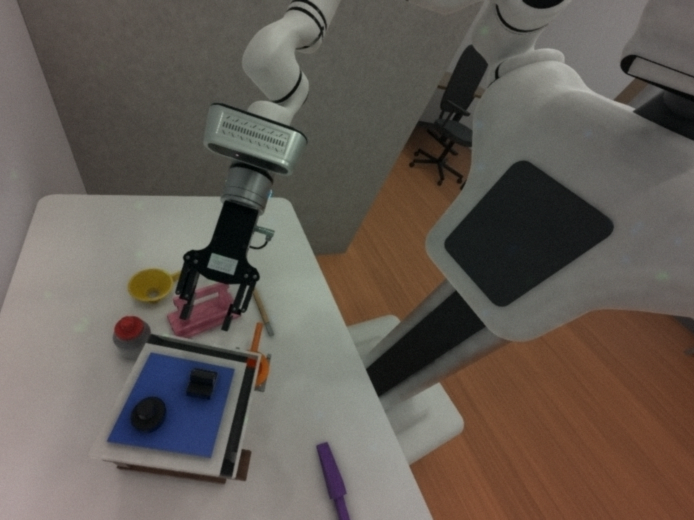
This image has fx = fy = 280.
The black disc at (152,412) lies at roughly 0.248 metres from the camera.
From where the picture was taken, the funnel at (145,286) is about 0.475 metres away.
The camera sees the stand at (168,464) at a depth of 0.260 metres.
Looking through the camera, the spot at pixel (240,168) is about 0.318 metres away.
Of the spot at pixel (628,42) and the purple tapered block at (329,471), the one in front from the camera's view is the spot at pixel (628,42).
